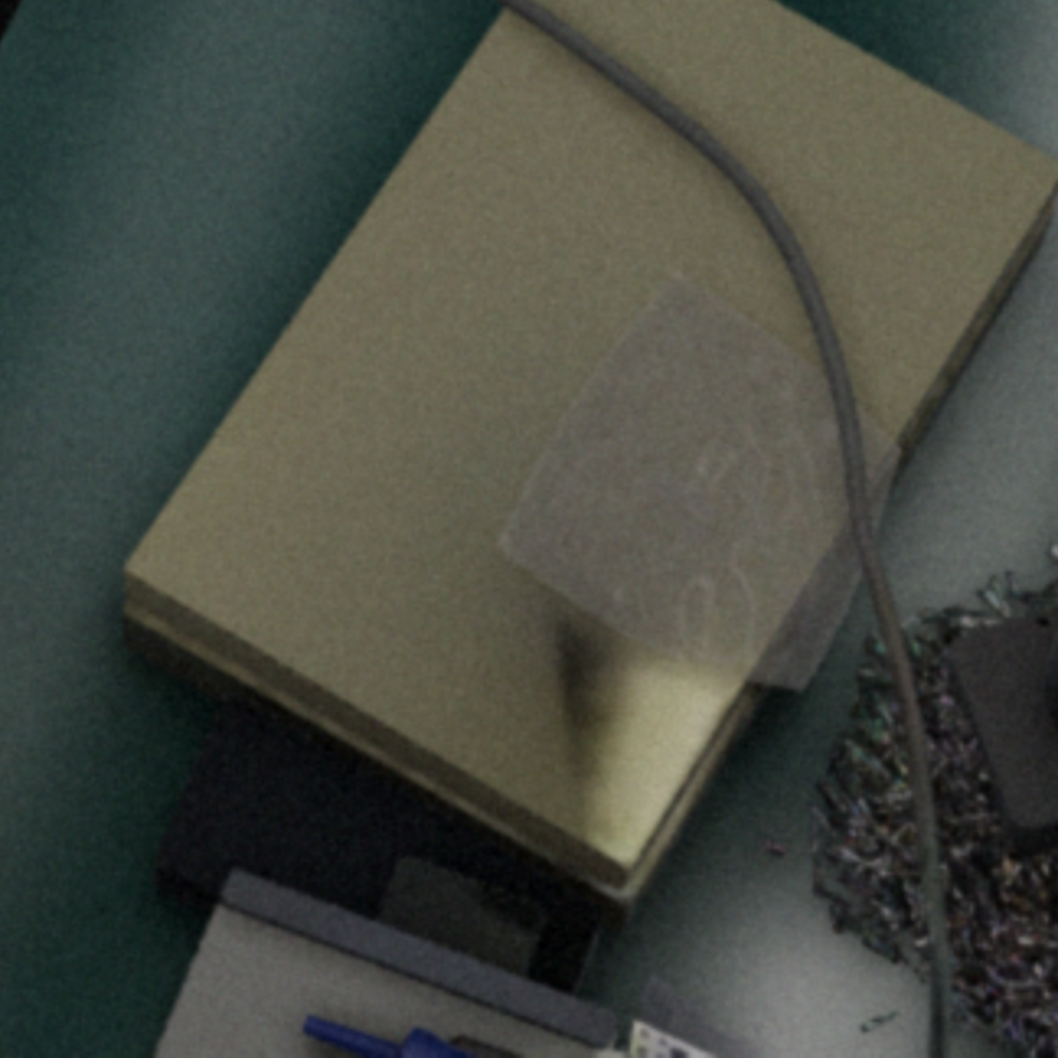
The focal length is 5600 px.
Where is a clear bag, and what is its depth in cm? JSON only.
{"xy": [749, 553], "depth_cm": 179.0}
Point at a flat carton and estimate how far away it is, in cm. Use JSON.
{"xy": [586, 755], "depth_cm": 177.0}
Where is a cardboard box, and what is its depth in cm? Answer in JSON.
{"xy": [187, 664], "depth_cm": 181.8}
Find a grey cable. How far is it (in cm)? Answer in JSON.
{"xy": [932, 906], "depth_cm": 177.9}
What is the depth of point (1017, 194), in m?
1.853
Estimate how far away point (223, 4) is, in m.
1.930
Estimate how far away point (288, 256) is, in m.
1.896
